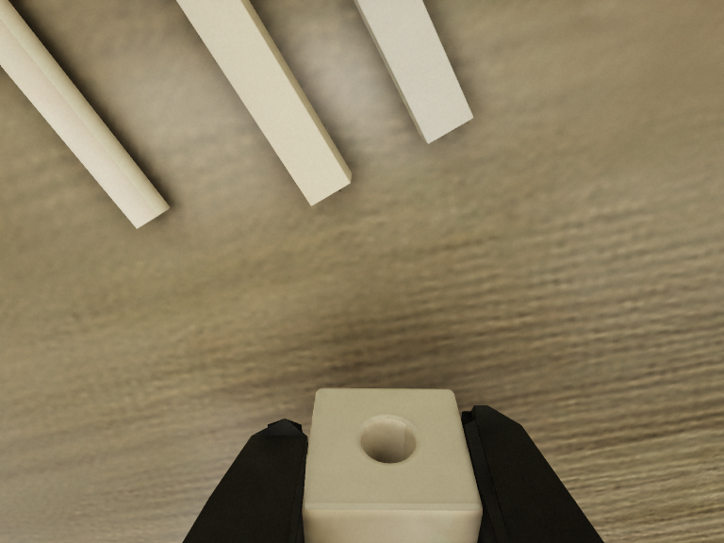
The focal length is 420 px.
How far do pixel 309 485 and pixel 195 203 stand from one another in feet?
0.22

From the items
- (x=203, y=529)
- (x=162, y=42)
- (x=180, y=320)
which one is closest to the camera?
(x=203, y=529)

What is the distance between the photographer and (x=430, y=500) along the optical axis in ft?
0.22

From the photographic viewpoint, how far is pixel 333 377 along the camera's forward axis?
117 millimetres

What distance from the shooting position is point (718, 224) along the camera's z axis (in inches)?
3.88

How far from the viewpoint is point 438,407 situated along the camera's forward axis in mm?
86

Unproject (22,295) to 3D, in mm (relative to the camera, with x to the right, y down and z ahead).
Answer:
(-87, 6, 107)

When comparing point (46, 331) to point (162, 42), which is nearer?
point (162, 42)

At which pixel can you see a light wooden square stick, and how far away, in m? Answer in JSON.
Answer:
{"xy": [229, 34], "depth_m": 0.073}

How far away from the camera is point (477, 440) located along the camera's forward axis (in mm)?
78

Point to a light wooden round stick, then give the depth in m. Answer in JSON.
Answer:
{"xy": [59, 104], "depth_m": 0.081}

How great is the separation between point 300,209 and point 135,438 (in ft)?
0.30

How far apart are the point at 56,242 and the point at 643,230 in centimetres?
14.1

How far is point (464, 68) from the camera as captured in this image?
0.279 ft

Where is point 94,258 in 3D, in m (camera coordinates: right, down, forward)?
(-0.066, -0.003, 0.103)

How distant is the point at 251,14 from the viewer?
74mm

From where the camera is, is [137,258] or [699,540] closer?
[137,258]

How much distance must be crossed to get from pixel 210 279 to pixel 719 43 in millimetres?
121

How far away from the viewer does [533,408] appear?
0.399ft
